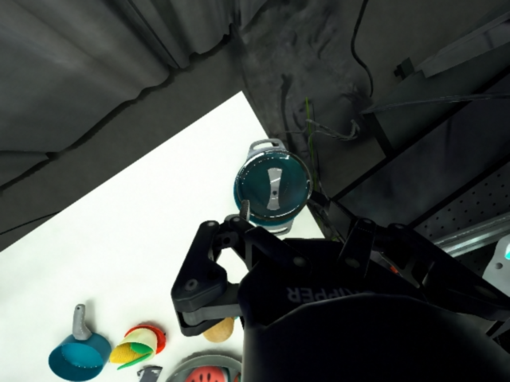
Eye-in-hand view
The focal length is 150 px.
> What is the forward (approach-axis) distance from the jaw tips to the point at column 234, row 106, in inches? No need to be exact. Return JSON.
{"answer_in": 6}
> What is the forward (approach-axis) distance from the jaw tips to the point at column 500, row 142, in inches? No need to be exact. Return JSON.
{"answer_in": 5}
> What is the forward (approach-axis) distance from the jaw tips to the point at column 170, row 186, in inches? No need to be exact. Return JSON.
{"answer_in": 4}
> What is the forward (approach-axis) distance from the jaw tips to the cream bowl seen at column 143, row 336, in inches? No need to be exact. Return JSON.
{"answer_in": 1}
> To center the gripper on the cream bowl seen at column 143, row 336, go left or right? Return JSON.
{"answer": "left"}
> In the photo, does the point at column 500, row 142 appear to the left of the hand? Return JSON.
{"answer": false}
